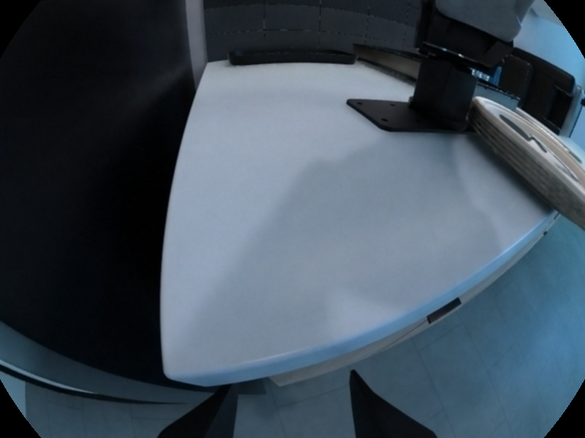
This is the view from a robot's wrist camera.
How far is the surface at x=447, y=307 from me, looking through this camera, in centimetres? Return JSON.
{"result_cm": 26.9}

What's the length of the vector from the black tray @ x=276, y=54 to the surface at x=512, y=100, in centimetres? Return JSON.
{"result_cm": 44.8}

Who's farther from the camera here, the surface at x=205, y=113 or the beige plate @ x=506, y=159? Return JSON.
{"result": "surface at x=205, y=113"}

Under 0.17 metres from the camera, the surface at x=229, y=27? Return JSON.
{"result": false}

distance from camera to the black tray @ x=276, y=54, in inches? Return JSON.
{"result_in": 14.4}

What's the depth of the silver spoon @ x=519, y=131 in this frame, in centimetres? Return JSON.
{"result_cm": 13.3}

